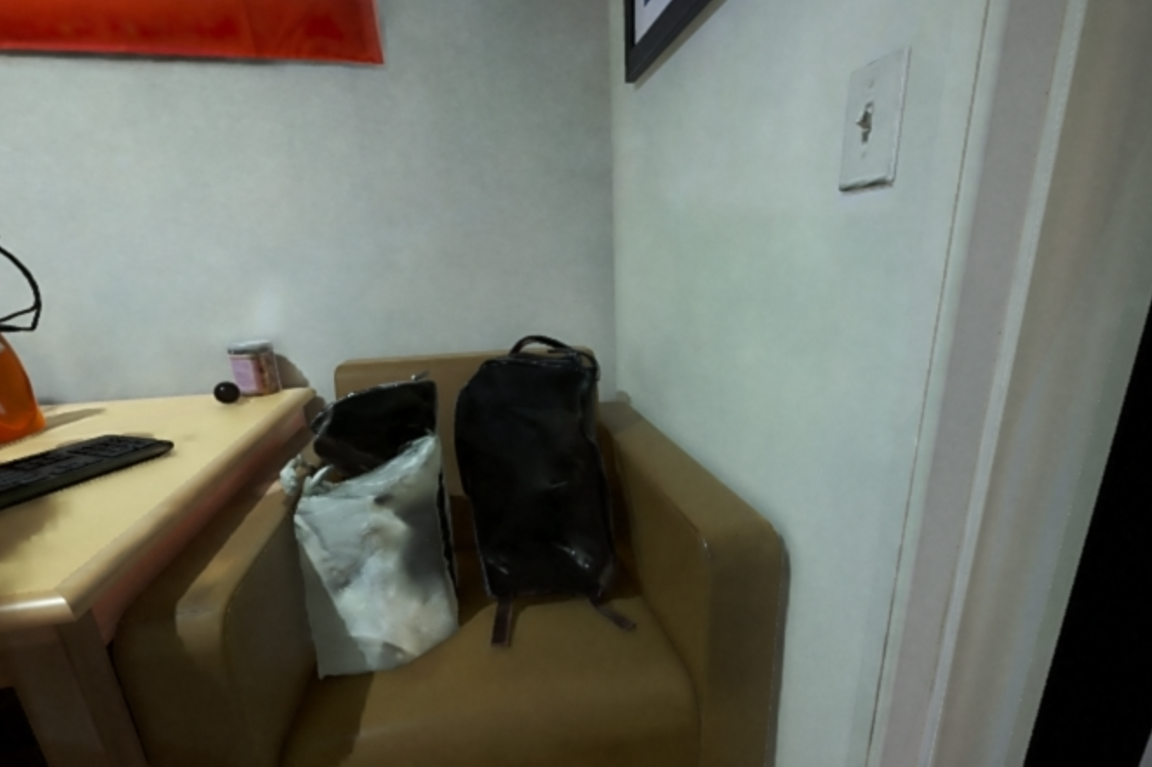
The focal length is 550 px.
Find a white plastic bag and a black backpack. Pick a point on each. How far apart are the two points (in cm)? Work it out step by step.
White plastic bag: pixel (368, 623), depth: about 79.9 cm
Black backpack: pixel (561, 512), depth: about 97.4 cm
Gap in the image plane: about 30.7 cm
Depth gap = 97.4 - 79.9 = 17.5 cm
Distance = sqrt(gap in the image plane^2 + depth gap^2) = sqrt(30.7^2 + 17.5^2) = 35.3 cm
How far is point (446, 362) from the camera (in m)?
1.178
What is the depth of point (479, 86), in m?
1.216
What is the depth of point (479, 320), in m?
1.365
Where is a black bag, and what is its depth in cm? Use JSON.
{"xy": [359, 433], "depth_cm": 83.9}
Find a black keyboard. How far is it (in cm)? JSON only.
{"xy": [46, 472], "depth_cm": 72.3}
